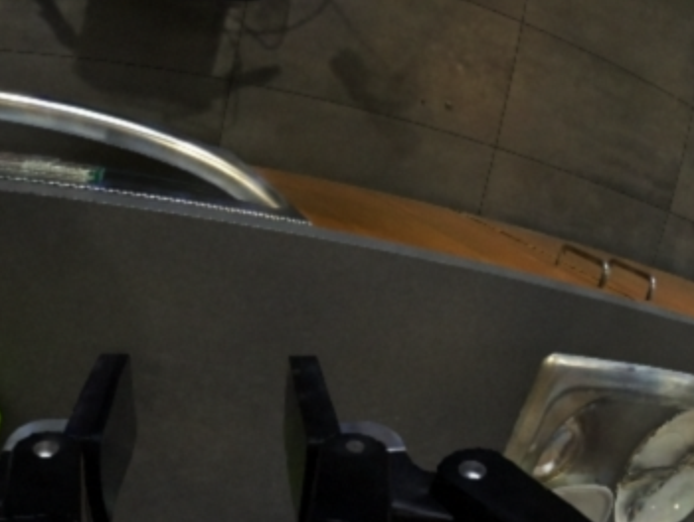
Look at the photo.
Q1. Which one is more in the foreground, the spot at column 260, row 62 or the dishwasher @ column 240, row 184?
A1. The dishwasher @ column 240, row 184.

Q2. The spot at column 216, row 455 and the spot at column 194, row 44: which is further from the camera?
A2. The spot at column 194, row 44.

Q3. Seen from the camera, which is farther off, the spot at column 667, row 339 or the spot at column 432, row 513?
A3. The spot at column 667, row 339.

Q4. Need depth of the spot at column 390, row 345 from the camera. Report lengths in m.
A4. 0.409 m.

